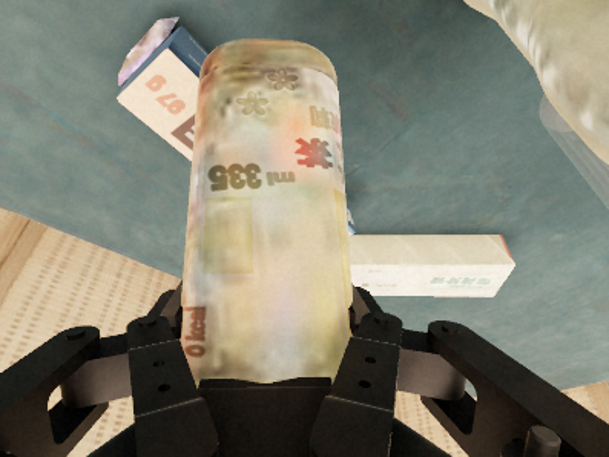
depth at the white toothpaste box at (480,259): 38 centimetres.
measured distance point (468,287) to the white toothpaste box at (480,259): 4 centimetres.
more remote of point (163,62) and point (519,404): Point (163,62).
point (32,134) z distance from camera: 30 centimetres.
